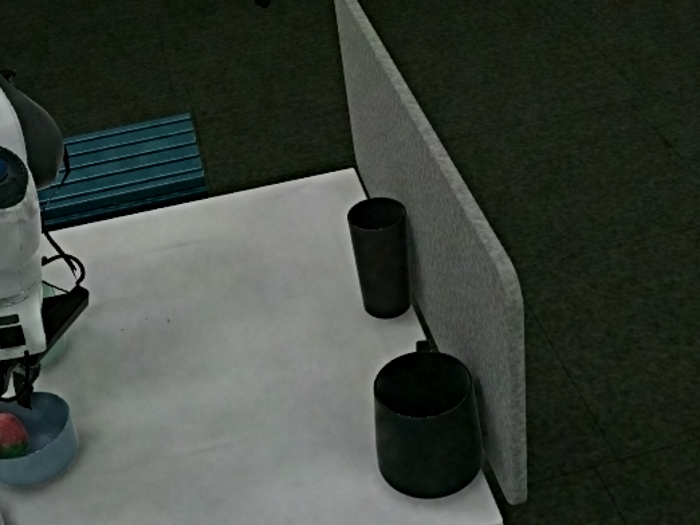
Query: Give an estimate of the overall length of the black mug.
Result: 0.18 metres
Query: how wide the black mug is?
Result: 0.11 metres
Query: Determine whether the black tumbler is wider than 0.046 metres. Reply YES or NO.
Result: YES
